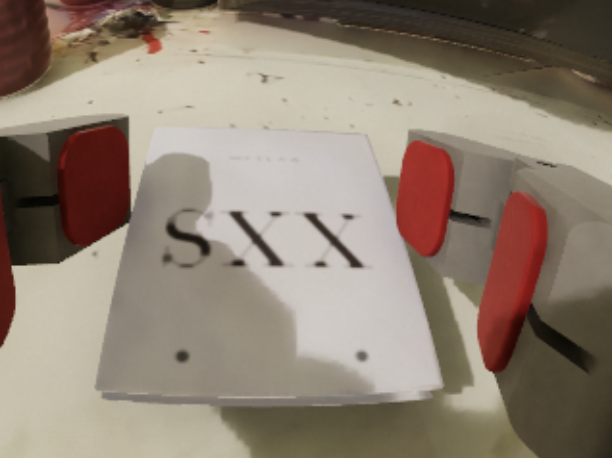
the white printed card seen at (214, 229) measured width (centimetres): 9
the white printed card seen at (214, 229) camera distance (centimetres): 14
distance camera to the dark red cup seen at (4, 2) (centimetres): 21
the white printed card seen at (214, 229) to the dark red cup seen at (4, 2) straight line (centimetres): 21
